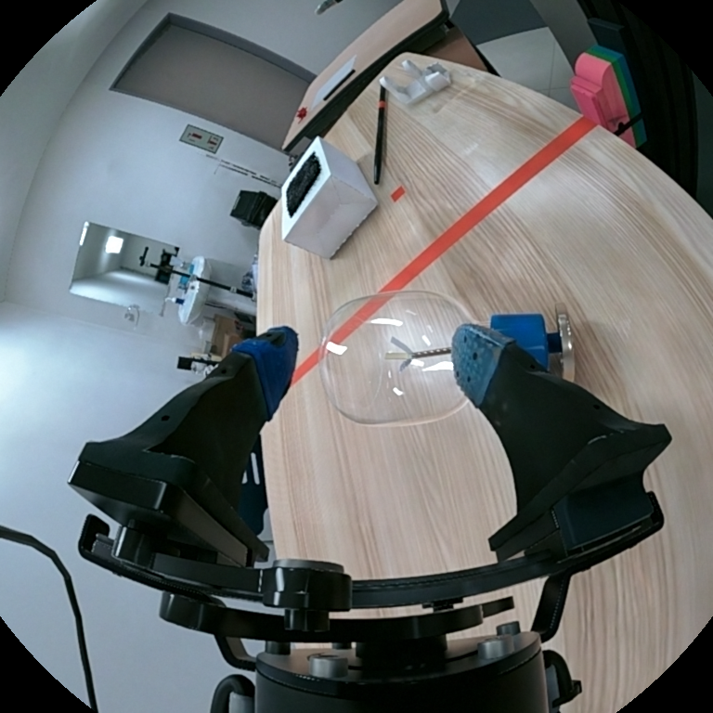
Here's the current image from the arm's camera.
<question>Need depth of the black fur cloth seen at x=304, y=180 from the camera. Use cm. Round it. Just the number.</question>
<answer>36</answer>
<question>Is the white holder stand seen at x=427, y=81 nearer the camera than the black rod seen at x=379, y=141, or is it the reverse?</question>
<answer>white holder stand</answer>
<question>Checking: how far is the white box seen at x=346, y=209 from my camera right now, in cm? Round it. Just the number.</question>
<answer>36</answer>
<question>How distant is the black fur cloth seen at x=304, y=180 from the white box seen at x=346, y=209, in cm? Round it. Just the number.</question>
<answer>8</answer>
<question>Estimate how far from the lens the surface at x=553, y=238 is. Use cm. Round it. Just the number.</question>
<answer>18</answer>
<question>How far away from the viewer does the surface at x=353, y=110 sit, in cm? Round it. Just the number.</question>
<answer>50</answer>
